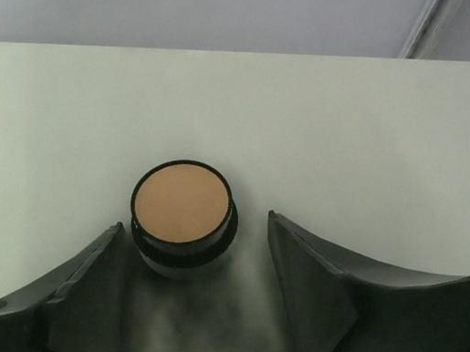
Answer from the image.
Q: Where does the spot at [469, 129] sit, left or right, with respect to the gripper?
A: right
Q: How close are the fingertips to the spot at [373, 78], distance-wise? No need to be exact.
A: I'd put it at 15cm.
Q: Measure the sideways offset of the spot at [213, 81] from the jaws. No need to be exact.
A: 2cm right, approximately.
